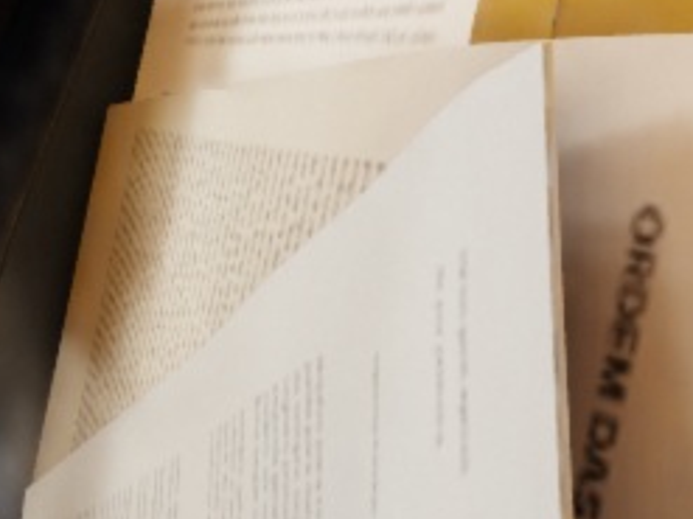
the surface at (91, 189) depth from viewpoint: 37.9 cm
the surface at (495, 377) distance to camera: 11.7 cm
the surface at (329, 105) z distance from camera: 19.8 cm
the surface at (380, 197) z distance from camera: 15.5 cm
